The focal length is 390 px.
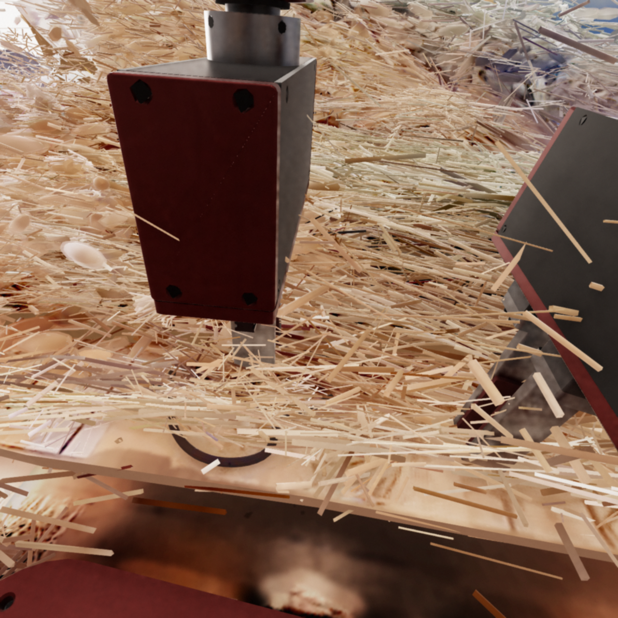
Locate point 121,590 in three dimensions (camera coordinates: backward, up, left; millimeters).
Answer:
(-306, -221, 147)

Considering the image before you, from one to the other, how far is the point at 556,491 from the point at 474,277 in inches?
5.13

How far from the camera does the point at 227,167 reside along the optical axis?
0.106m

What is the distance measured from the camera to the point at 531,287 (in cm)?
17.4

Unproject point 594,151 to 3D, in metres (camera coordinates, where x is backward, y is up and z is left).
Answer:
(-0.160, 0.065, -0.117)

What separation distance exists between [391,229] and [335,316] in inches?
2.93

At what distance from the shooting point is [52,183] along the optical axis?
1.097 ft

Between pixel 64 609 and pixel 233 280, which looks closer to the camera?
pixel 233 280

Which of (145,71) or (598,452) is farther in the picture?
(598,452)

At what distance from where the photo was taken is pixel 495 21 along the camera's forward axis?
0.479 metres

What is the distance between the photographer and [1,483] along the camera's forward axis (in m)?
0.249

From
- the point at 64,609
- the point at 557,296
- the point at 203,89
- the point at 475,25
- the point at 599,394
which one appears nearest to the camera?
the point at 203,89

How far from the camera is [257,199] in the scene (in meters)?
0.110

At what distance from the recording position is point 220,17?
0.454 feet

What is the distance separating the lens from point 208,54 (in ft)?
0.496

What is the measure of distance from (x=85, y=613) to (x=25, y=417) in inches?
7.13

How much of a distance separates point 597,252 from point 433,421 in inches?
4.72
